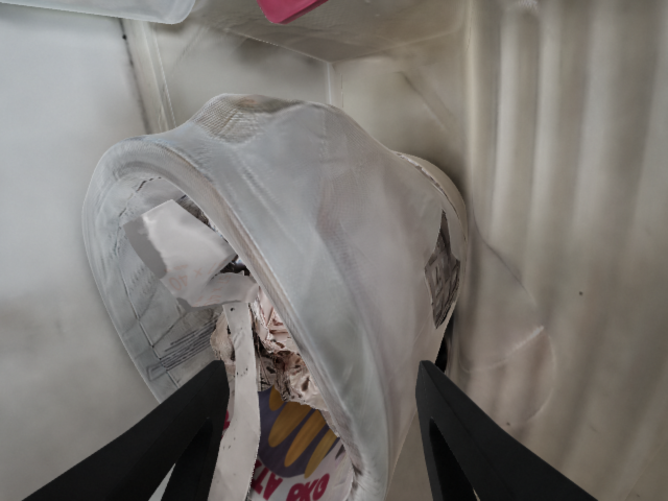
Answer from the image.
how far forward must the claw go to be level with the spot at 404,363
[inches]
1.9 in
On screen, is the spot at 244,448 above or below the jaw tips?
below
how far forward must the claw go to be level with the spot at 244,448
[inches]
3.1 in
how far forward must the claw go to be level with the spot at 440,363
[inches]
9.1 in
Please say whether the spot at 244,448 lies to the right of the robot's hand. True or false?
false
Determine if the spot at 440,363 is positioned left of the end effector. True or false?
false
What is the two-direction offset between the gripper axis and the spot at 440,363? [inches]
5.2 in right, then 9.1 in down
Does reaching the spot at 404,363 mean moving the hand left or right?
right
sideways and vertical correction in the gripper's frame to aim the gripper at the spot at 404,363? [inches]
1.5 in right, then 1.7 in down
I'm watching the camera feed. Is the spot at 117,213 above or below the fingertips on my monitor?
above
